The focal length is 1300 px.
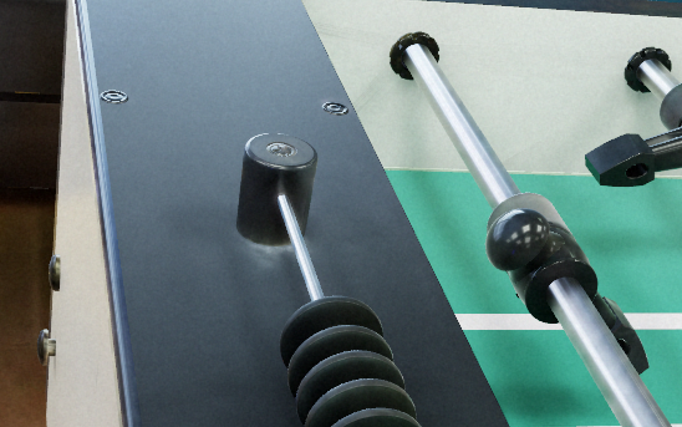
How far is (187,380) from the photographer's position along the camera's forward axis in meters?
0.398

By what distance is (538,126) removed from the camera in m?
0.795

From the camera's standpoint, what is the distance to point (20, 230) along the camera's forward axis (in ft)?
6.723

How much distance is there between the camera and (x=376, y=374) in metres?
0.365

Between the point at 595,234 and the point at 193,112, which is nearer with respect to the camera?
the point at 193,112

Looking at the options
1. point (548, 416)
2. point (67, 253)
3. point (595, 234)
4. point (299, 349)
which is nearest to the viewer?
point (299, 349)

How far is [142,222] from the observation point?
47.2cm

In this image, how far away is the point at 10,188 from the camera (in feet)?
7.072

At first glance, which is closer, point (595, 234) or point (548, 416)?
point (548, 416)

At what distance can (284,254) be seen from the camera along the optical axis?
468 millimetres

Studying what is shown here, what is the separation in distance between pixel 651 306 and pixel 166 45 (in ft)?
0.963

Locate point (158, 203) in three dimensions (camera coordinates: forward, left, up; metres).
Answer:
(0.485, 0.068, 0.004)

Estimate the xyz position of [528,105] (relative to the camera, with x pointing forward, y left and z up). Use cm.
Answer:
(78.6, -11.3, 6.5)

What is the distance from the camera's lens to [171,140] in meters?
0.529

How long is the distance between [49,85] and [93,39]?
1380 millimetres

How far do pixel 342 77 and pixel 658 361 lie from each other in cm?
23.9

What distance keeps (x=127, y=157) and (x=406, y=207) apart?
0.269 meters
